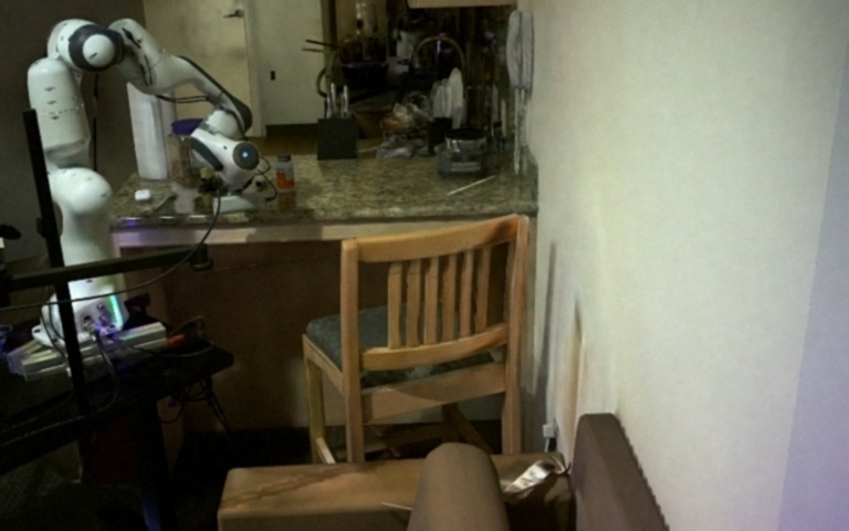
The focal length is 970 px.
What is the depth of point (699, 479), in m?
1.362
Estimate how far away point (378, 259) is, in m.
2.234
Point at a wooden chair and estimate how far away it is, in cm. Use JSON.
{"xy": [453, 367], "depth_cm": 253.7}
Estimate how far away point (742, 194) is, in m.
1.159
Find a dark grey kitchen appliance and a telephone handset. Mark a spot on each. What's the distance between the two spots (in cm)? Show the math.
Dark grey kitchen appliance: at (470, 146), depth ≈ 285.2 cm
Telephone handset: at (510, 40), depth ≈ 265.3 cm
Offset in the image plane ≈ 28.4 cm
Depth offset = 285.2 - 265.3 = 19.9 cm
Distance = √(offset in the image plane² + depth offset²) = √(28.4² + 19.9²) = 34.7 cm
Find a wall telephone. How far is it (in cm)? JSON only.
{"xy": [528, 39], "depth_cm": 264.7}
